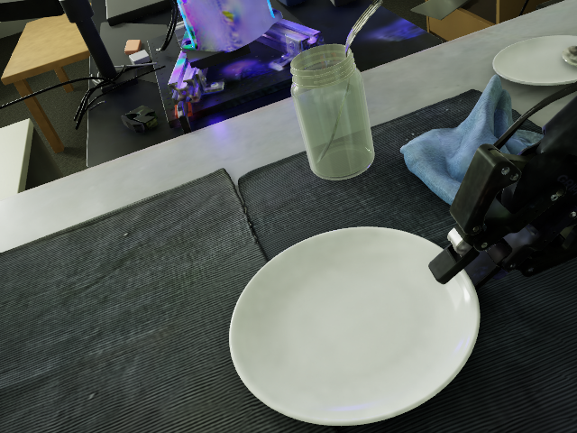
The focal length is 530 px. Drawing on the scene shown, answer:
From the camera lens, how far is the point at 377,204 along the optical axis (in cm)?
55.5

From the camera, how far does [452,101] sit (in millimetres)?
677

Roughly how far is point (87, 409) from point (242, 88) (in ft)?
1.916

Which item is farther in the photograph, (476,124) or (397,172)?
(397,172)

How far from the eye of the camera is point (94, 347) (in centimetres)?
49.0

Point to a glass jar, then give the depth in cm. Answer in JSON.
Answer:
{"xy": [333, 86], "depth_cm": 53.4}

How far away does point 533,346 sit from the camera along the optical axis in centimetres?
38.9

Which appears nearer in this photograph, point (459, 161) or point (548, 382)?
point (548, 382)

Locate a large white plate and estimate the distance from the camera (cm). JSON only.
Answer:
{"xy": [374, 311], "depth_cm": 43.8}

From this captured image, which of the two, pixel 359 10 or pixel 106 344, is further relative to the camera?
pixel 359 10

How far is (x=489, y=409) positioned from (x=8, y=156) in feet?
5.309

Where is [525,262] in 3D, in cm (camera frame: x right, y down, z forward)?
(18.2, 3.6, 41.0)

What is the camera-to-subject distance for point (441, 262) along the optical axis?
1.343 ft

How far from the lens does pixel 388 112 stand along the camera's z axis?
699 millimetres

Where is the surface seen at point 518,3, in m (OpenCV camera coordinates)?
(0.860, -0.796, 1.995)

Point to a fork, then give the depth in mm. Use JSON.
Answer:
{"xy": [355, 31], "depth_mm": 527}

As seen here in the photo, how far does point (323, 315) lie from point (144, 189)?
1.130 feet

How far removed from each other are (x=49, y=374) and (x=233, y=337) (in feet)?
0.591

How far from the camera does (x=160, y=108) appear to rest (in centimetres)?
92.9

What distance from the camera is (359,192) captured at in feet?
1.895
